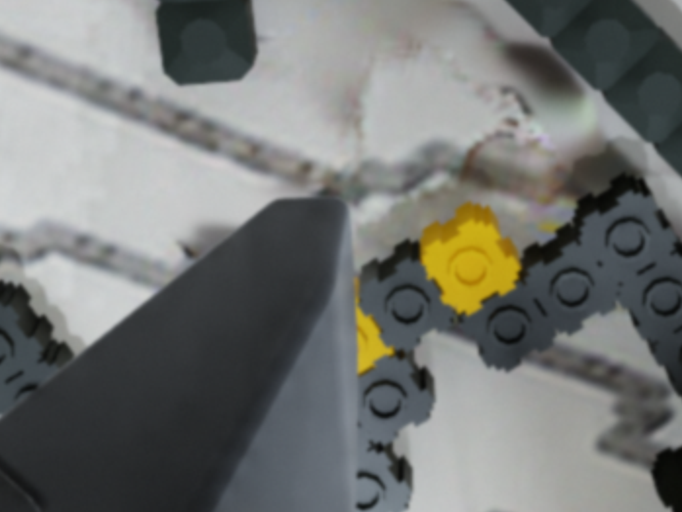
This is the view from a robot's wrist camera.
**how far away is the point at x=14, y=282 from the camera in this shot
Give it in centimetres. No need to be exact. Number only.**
20

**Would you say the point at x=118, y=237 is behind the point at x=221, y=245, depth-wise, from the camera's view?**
Yes.

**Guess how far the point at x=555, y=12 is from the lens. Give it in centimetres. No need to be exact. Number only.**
19

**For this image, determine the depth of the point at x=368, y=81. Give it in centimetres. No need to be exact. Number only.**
20

